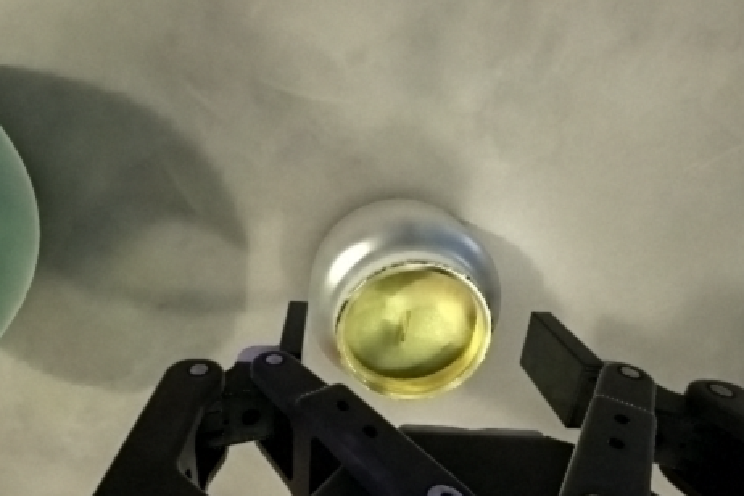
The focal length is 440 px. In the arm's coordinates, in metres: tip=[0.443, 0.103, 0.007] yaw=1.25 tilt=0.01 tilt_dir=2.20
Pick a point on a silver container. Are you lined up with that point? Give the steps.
Silver container: pixel (408, 297)
Where the gripper would land: (410, 311)
Gap right in the picture ≈ -0.001 m
Gap up in the picture ≈ 0.007 m
Picture right, in the arm's axes = (cos(yaw), sin(yaw)) = (cos(1.25), sin(1.25)) = (0.315, 0.949)
Picture up, in the arm's axes = (-sin(yaw), cos(yaw)) = (-0.949, 0.315)
Move = gap right × picture right + gap up × picture up = -0.001 × (0.315, 0.949) + 0.007 × (-0.949, 0.315) = (-0.007, 0.001) m
Goal = tip + move = (0.443, 0.103) + (-0.007, 0.001) = (0.436, 0.104) m
Length of the move = √((-0.007)² + 0.001²) = 0.007 m
Lined up (within 0.02 m)? 0.007 < 0.02, so yes
